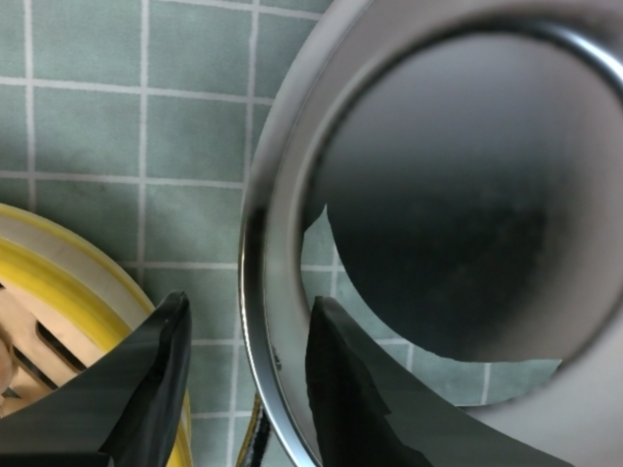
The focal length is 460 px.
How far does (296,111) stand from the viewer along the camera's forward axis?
14.4 centimetres

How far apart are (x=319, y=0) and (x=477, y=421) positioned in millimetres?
193

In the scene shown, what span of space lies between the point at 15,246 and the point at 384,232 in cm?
16.6

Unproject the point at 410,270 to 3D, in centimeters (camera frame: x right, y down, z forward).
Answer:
(5.0, 2.0, 24.9)

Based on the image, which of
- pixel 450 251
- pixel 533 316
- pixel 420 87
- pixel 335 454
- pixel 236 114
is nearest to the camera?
pixel 335 454

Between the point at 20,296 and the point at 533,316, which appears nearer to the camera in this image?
the point at 20,296

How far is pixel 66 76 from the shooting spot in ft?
0.605

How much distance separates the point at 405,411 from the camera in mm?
73

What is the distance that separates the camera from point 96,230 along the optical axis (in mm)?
199

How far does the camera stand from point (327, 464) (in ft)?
0.324

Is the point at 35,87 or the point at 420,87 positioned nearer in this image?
the point at 35,87

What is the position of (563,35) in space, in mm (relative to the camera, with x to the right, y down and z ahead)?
(121, -97, 247)

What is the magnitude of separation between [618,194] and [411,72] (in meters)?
0.139

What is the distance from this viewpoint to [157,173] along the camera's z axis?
20.2cm

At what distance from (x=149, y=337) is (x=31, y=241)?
0.354ft

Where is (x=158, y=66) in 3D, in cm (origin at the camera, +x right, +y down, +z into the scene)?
(-6.7, -7.3, 19.5)

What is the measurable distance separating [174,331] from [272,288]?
4.55 inches

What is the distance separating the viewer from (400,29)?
214mm

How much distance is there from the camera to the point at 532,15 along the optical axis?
0.781 ft

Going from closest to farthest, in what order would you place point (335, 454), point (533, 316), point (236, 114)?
point (335, 454), point (236, 114), point (533, 316)

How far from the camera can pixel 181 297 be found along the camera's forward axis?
0.352ft

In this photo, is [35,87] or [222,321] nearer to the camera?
[35,87]
